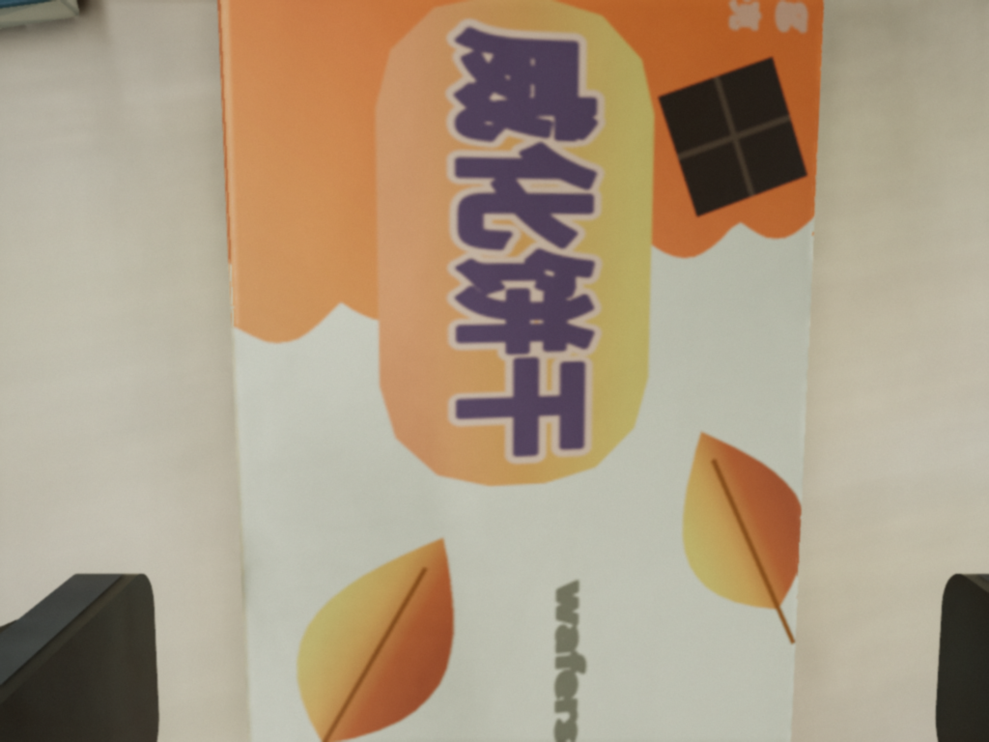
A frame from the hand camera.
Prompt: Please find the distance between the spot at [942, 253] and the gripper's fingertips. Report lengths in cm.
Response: roughly 14.6 centimeters

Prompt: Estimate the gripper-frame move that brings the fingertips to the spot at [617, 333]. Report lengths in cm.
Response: right by 1.2 centimeters, up by 3.2 centimeters, forward by 3.4 centimeters

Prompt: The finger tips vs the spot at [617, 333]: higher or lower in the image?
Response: lower

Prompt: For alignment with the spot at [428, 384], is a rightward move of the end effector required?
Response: no

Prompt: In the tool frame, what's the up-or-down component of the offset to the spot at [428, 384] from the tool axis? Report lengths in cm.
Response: up by 2.5 centimeters

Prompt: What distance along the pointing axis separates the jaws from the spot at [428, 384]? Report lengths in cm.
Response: roughly 2.8 centimeters

